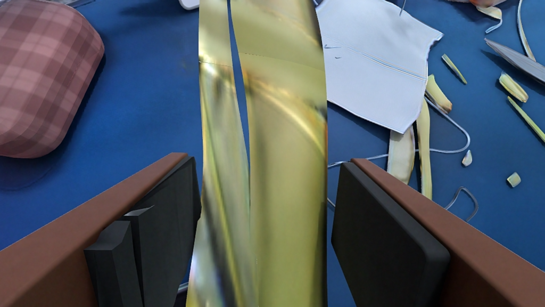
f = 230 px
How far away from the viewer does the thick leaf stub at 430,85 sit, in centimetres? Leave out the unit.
25.4

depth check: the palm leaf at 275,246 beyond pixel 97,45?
no

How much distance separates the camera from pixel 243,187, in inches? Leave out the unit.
2.7

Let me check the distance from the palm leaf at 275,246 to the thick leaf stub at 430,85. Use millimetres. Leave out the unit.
278

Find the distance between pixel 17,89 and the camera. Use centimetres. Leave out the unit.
17.9

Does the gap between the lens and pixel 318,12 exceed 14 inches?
no

